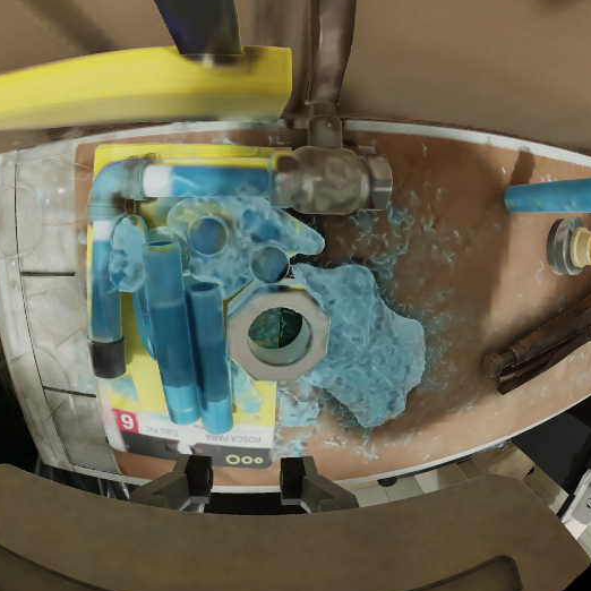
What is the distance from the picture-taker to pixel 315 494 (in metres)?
0.112

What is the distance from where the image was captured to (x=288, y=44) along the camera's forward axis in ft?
0.511

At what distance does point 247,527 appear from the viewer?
3.07 inches

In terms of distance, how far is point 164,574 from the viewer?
5.5 centimetres

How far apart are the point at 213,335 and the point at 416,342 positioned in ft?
0.438

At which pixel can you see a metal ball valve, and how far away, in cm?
(344, 180), 14.8 cm

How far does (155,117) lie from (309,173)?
9.4 centimetres

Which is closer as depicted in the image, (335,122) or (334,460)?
(335,122)

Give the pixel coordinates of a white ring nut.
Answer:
(265, 296)

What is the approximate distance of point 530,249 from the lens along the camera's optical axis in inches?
8.43

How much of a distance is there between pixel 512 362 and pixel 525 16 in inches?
9.53

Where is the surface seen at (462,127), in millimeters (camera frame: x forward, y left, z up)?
(310, -210, 192)

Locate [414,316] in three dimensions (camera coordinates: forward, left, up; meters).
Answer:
(0.211, -0.083, -0.016)

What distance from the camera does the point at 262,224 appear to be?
16.3 centimetres

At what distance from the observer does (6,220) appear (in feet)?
0.526

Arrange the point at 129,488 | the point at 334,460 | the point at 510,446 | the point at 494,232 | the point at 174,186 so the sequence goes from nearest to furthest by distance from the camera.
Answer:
the point at 174,186, the point at 494,232, the point at 334,460, the point at 129,488, the point at 510,446

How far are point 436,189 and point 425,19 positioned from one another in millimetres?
110

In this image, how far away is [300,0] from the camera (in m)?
0.109

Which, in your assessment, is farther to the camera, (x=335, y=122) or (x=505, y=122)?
(x=505, y=122)
